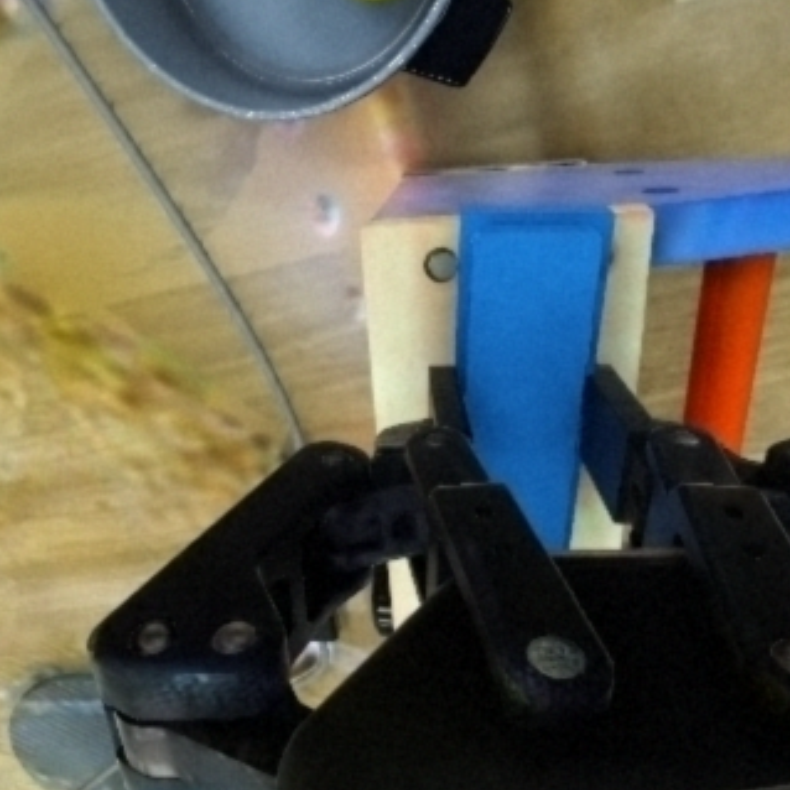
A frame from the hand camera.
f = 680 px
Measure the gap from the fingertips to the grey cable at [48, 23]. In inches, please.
9.5 in
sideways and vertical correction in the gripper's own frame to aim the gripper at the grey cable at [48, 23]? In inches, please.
6.5 in left, 3.5 in up
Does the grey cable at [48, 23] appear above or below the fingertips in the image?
above
